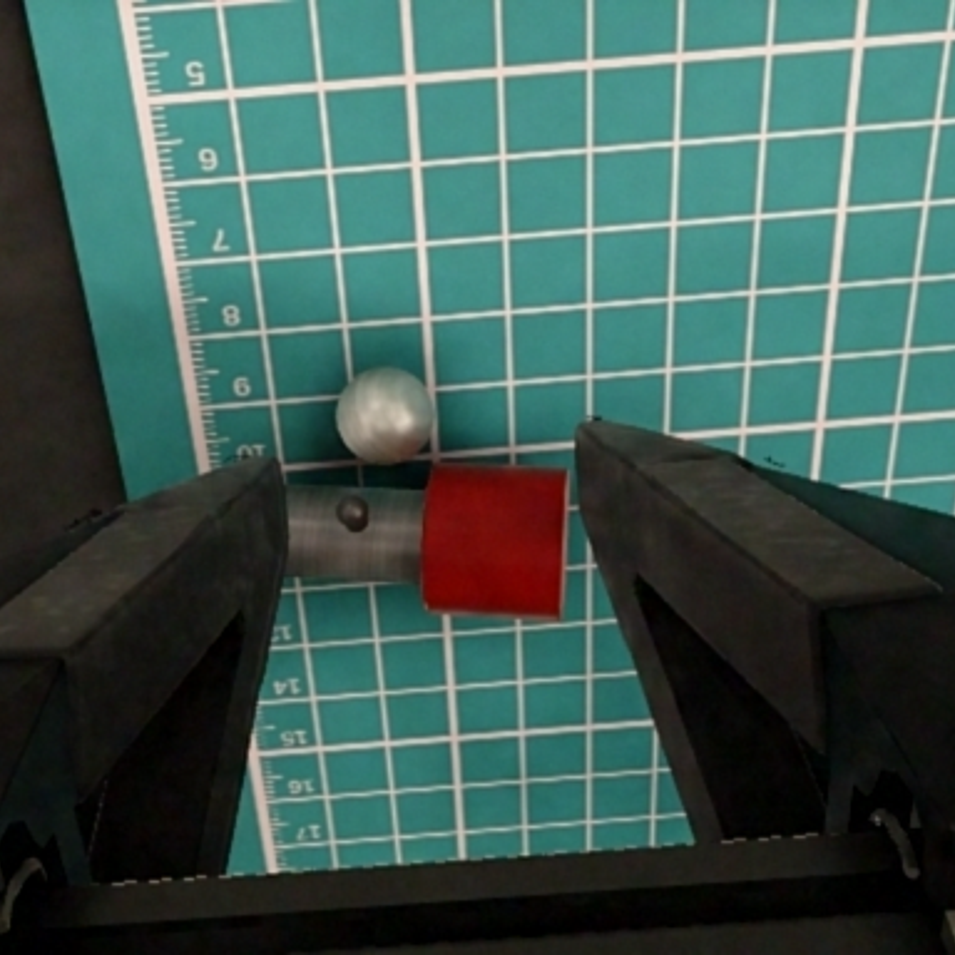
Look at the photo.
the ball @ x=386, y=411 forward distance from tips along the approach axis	1.3 centimeters.
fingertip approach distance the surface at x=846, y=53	2.5 centimeters.
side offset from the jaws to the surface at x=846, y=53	Right: 4.8 centimeters.
